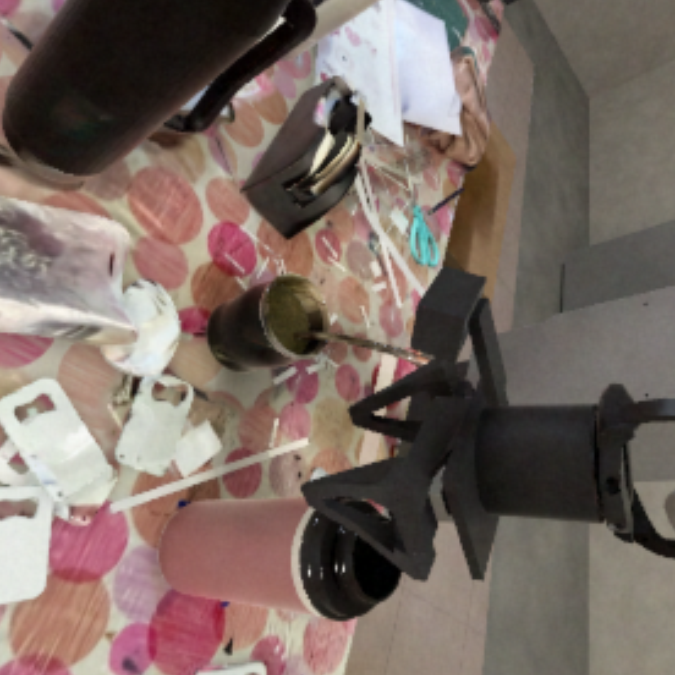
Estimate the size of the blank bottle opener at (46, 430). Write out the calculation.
Real size ≈ 8.5 cm
Edge pixels: (20, 389), (83, 488)
Size in pixels = √((83 − 20)² + (488 − 389)²) = 117 px
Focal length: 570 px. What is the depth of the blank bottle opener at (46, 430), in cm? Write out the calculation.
Depth = focal length × real size / size in pixels = 570 × 8.5 / 117 = 41.4 cm
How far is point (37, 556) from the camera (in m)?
0.392
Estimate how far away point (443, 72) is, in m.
0.933
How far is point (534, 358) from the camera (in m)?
0.765
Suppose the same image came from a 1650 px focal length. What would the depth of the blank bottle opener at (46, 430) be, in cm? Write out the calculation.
Depth = focal length × real size / size in pixels = 1650 × 8.5 / 117 = 119.9 cm
